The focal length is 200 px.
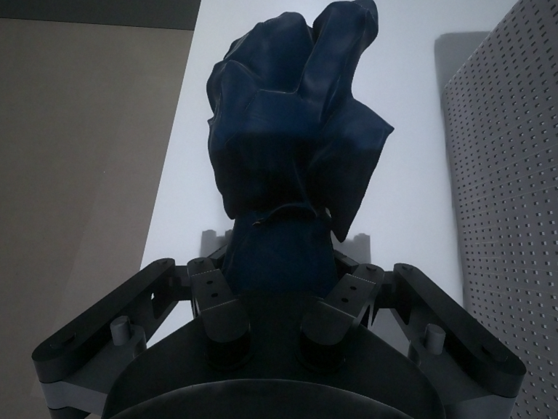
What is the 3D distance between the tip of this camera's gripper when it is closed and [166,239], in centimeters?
10.1

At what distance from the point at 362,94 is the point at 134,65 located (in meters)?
1.536

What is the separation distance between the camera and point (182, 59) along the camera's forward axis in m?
1.163

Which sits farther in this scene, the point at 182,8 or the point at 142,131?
the point at 182,8

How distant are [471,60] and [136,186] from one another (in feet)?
3.991

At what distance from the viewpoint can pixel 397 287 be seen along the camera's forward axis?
9.8 centimetres

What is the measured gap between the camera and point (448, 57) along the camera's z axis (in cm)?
20.4

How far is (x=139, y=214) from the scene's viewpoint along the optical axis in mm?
969

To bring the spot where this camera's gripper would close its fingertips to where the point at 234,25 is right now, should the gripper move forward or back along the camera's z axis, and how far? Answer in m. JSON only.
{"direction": "forward", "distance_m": 0.071}

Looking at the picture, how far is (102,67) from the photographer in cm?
116.9

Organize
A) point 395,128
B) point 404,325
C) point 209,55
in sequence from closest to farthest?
point 404,325
point 395,128
point 209,55

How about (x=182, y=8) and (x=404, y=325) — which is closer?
(x=404, y=325)

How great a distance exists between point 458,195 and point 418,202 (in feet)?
0.102

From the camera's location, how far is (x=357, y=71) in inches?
8.02

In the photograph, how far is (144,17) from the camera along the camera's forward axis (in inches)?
48.63

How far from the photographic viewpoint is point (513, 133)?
12.6cm

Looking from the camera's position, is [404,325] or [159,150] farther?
[159,150]

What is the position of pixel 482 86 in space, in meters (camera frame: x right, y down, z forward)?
(0.154, -0.093, 0.150)

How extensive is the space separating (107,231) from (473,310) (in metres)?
1.268

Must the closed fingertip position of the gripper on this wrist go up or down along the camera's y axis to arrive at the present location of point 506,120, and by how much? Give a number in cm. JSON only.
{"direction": "up", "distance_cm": 9.0}

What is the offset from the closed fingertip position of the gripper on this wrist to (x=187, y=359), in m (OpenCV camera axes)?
(-0.026, 0.010, -0.097)

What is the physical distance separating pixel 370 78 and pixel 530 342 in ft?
0.761

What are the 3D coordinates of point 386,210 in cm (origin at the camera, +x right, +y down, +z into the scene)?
(9.3, 0.1, 17.2)

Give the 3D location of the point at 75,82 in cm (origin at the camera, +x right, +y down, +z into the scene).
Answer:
(-118.5, -74.0, 115.2)

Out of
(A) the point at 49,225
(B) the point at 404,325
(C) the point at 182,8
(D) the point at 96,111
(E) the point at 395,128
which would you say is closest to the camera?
(B) the point at 404,325

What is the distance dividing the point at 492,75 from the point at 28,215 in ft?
5.391

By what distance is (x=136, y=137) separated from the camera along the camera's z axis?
1.061 metres
